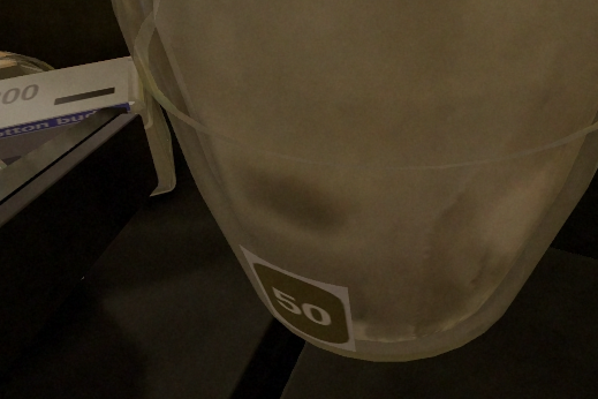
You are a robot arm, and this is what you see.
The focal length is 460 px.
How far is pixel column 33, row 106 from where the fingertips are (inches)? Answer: 7.2 inches
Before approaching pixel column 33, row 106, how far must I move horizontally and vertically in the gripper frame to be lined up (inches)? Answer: left: 5.7 inches; down: 1.3 inches
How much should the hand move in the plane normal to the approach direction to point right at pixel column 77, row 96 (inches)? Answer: left: 5.1 inches; down: 1.2 inches
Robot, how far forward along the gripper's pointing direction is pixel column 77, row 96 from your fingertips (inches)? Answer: 4.5 inches
